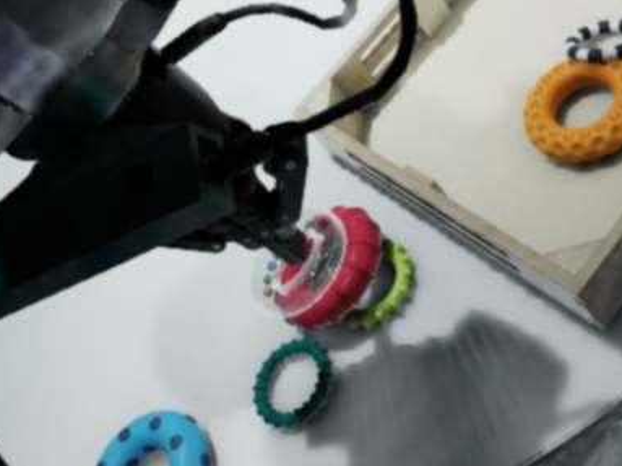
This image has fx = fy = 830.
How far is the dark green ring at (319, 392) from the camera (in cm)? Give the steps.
Physical span ≈ 6.2 cm
Edge pixels: (274, 426), (311, 341)
Apparent span = √((311 - 274)² + (426 - 341)²) = 93 px
Distance from the camera = focal length · physical span / apparent span = 830 · 6.2 / 93 = 55.3 cm
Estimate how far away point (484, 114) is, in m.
0.631
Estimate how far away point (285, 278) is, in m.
0.599
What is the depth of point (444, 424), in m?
0.512
